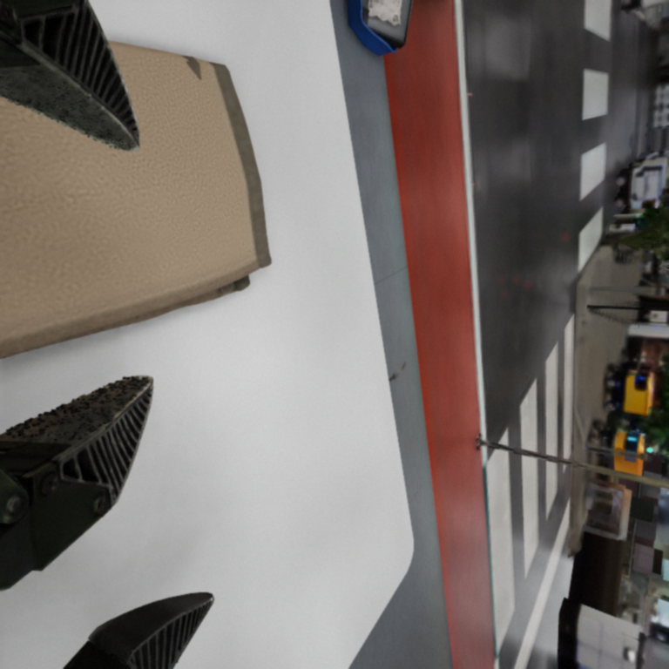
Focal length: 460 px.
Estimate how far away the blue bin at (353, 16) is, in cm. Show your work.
True size ≈ 24.7 cm
Edge pixels: (347, 2), (385, 53)
Apparent size = √((385 − 347)² + (53 − 2)²) = 64 px
Distance from the camera = focal length × true size ÷ apparent size = 460 × 24.7 ÷ 64 = 177.5 cm
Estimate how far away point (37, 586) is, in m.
0.28
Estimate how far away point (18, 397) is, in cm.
26.6
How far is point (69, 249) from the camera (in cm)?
25.6
